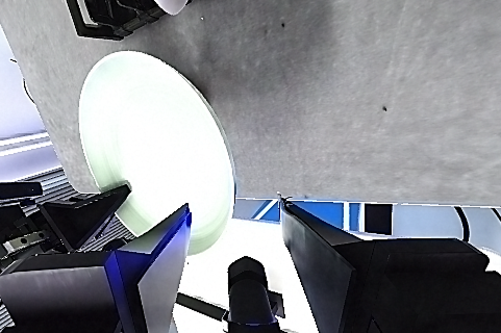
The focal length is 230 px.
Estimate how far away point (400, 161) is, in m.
0.288
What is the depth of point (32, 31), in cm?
57.2
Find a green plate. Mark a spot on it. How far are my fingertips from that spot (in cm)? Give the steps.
Where the fingertips would meet: at (234, 210), depth ≈ 13.7 cm
Green plate: at (143, 152), depth ≈ 24.6 cm
Forward = object depth - fingertip depth = 24.6 - 13.7 = 10.9 cm
Right of the fingertips ≈ -9.6 cm
Down from the fingertips ≈ -4.3 cm
Total distance = sqrt(forward^2 + right^2 + down^2) = sqrt(10.9^2 + (-9.6)^2 + (-4.3)^2) = 15.1 cm
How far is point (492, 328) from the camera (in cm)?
4.5
